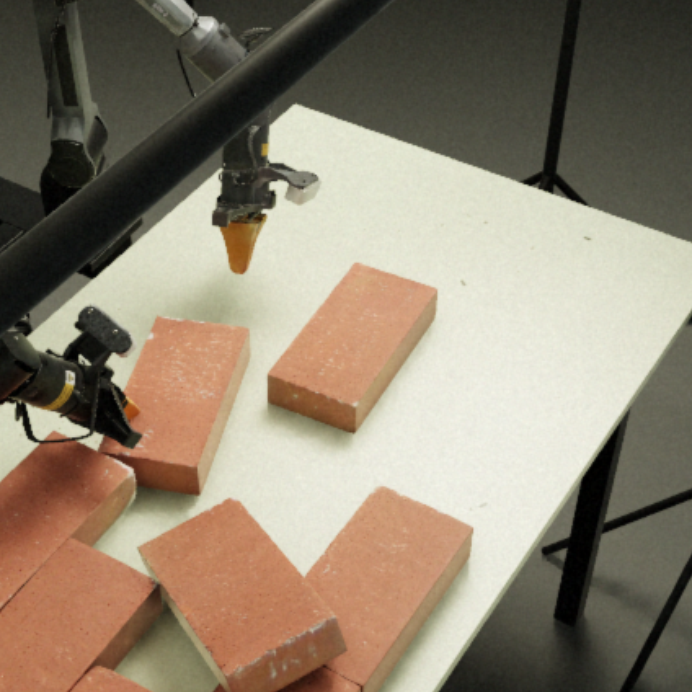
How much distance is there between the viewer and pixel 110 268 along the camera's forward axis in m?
1.883

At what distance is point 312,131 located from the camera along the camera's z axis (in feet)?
6.979

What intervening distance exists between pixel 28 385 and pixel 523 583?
1.264m

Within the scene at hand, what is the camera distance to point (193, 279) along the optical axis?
1.868m

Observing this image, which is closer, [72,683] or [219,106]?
[219,106]

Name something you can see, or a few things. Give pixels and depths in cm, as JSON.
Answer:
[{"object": "large red brick", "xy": [4, 524], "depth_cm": 148.6}]

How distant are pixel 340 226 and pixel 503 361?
1.116 feet

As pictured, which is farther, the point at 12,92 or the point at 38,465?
the point at 12,92

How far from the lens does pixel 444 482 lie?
161.1 centimetres

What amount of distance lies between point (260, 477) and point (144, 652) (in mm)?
268

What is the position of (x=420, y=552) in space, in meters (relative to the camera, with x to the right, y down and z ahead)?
(0.078, 0.217, 1.471)

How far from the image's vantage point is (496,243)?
6.343ft

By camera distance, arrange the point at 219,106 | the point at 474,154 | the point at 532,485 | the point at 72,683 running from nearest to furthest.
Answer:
the point at 219,106
the point at 72,683
the point at 532,485
the point at 474,154

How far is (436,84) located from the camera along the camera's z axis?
3610 millimetres

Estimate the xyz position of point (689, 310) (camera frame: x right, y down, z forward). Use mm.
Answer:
(444, -45, 1838)

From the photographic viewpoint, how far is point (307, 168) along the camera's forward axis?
2.056 metres

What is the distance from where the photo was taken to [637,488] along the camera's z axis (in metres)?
2.610

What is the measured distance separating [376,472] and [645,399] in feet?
4.228
